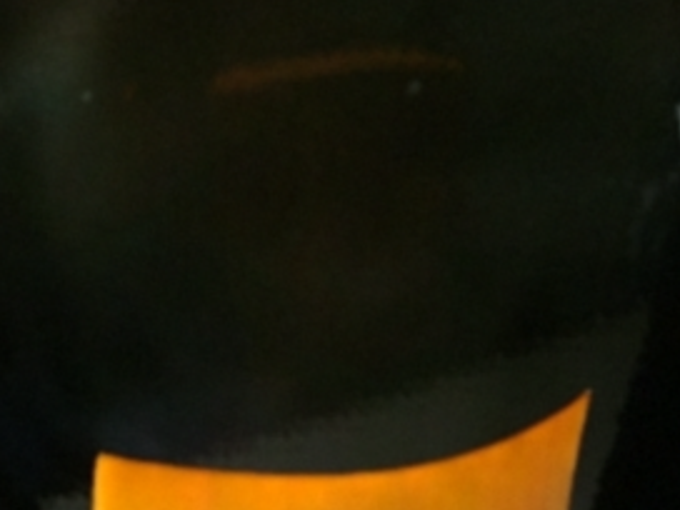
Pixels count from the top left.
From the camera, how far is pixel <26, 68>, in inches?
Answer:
5.2 inches.
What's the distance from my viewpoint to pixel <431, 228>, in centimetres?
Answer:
15.2 centimetres.
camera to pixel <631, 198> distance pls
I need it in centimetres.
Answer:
14.9 centimetres.
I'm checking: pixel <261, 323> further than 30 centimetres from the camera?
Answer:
No.
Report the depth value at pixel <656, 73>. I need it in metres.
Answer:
0.134 metres.
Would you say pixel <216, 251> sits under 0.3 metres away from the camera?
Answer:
Yes.
